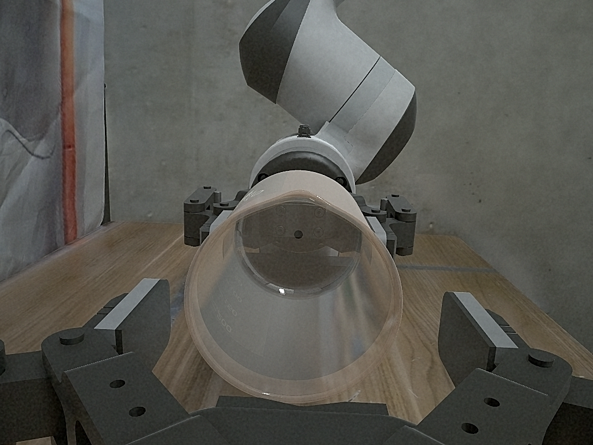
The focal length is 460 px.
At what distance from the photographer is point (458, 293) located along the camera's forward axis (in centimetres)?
13.8

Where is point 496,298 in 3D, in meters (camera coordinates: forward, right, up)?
(0.654, 0.281, -0.106)

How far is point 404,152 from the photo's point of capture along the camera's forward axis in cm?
95.4

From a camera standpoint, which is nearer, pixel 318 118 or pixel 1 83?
pixel 318 118

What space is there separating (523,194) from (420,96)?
0.296 m

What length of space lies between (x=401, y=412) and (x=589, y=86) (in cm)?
82.7

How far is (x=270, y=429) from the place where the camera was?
0.076 m

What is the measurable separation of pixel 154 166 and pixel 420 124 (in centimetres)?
55.9

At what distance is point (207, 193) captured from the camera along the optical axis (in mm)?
289

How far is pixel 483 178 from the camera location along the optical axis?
0.957 m

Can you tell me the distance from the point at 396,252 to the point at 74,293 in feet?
1.642

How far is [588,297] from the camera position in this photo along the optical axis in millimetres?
999

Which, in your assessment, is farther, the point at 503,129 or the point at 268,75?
the point at 503,129

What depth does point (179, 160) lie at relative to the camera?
98.1 cm

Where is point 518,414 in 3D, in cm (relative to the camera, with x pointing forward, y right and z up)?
(7.3, 3.5, -3.0)

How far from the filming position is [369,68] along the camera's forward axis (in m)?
0.412

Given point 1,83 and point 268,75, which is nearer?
point 268,75

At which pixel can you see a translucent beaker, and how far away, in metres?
[313, 276], 0.249 metres
